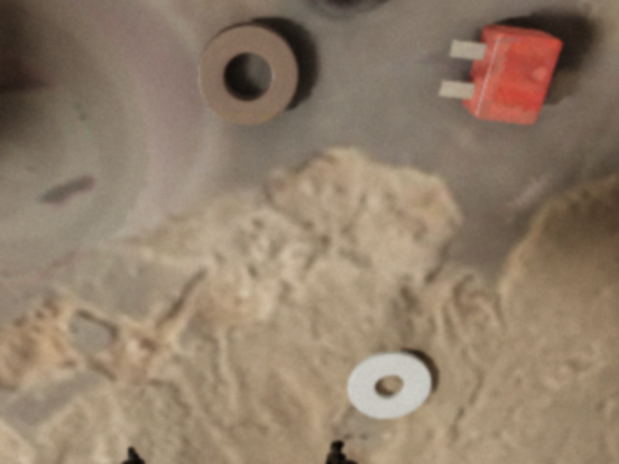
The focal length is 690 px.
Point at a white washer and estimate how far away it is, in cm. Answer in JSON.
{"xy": [370, 398], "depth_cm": 21.4}
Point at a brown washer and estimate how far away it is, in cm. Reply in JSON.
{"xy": [278, 51], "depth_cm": 16.2}
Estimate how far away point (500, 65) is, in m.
0.158
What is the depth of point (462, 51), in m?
0.161
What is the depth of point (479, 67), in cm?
16.3
